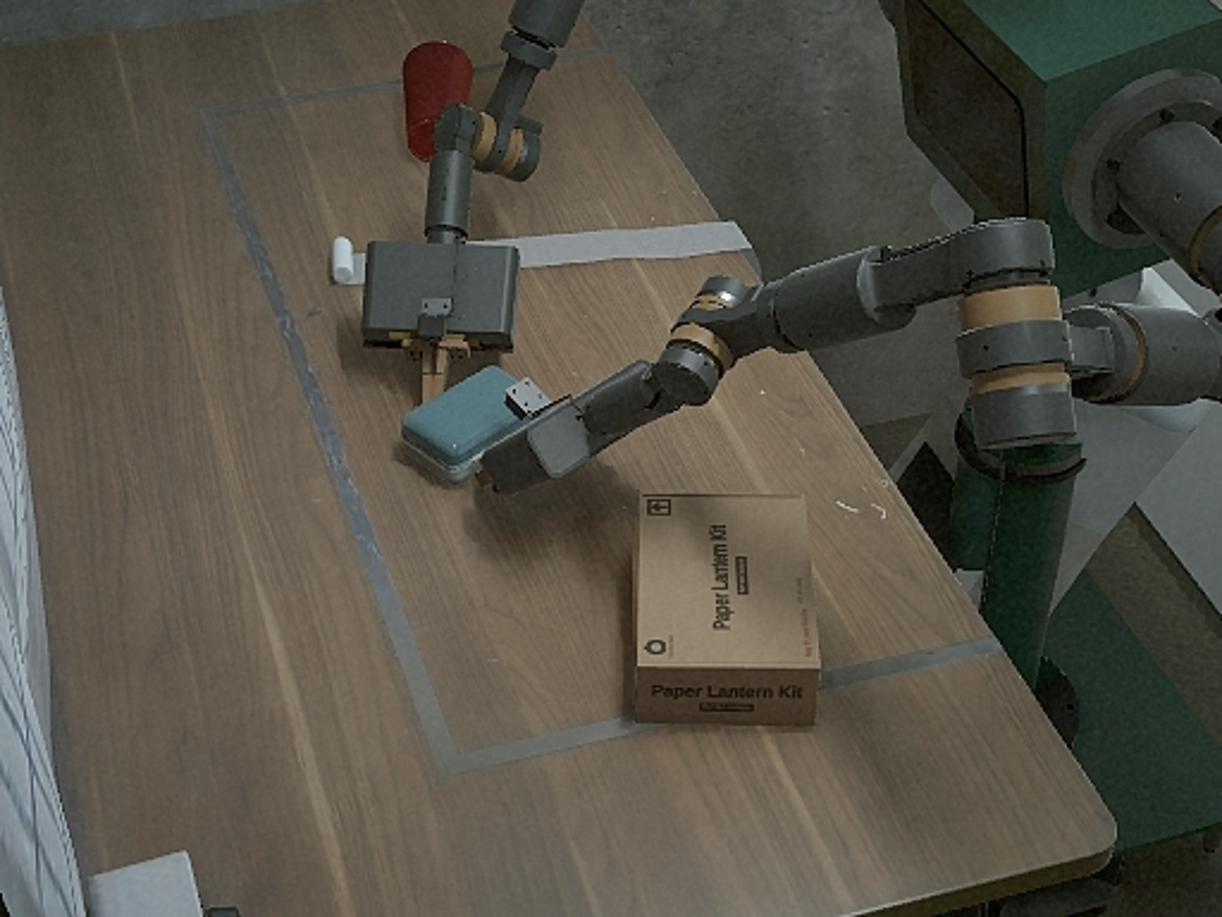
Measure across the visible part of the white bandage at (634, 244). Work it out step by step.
Actual size ≈ 25.9 cm
Opposite edges: (508, 238), (754, 251)
Size in the image = √((754 − 508)² + (251 − 238)²) = 246 px
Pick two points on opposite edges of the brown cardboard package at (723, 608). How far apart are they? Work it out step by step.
Actual size ≈ 14.3 cm
Opposite edges: (633, 608), (815, 608)
Size in the image = 815 − 633 = 182 px
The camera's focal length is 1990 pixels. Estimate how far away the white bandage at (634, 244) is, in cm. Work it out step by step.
Depth = focal length × actual size / size in the image = 1990 × 25.9 / 246 = 209.5 cm
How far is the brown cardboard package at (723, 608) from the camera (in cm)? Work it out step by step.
Depth = focal length × actual size / size in the image = 1990 × 14.3 / 182 = 156.4 cm
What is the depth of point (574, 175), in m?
2.166
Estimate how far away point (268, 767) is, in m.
1.514
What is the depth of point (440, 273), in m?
1.848
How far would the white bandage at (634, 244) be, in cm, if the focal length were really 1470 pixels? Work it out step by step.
Depth = focal length × actual size / size in the image = 1470 × 25.9 / 246 = 154.8 cm
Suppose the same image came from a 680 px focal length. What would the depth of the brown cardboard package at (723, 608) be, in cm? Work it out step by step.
Depth = focal length × actual size / size in the image = 680 × 14.3 / 182 = 53.4 cm
